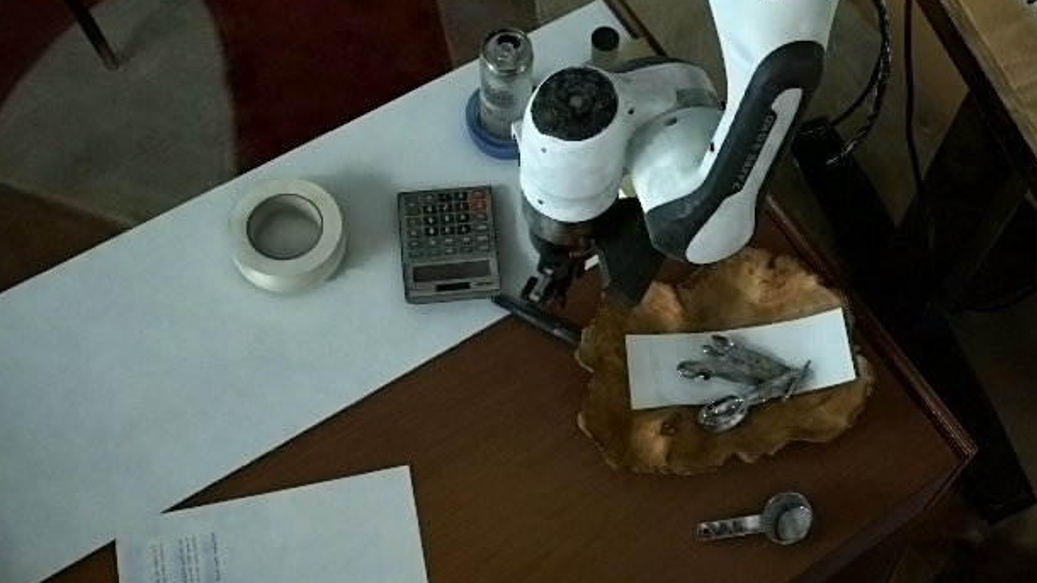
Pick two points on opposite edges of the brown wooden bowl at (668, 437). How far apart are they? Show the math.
True span ≈ 29.3 cm
Edges: (586, 396), (853, 326)
Apparent span = √((853 - 586)² + (396 - 326)²) = 276 px
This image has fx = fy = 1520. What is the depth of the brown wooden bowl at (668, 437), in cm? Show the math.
Distance = focal length · true span / apparent span = 1520 · 29.3 / 276 = 161.4 cm
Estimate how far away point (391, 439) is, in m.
1.541
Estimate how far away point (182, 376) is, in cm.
153.8
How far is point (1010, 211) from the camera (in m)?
1.708
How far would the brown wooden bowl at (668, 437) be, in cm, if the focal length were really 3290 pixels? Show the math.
Distance = focal length · true span / apparent span = 3290 · 29.3 / 276 = 349.3 cm
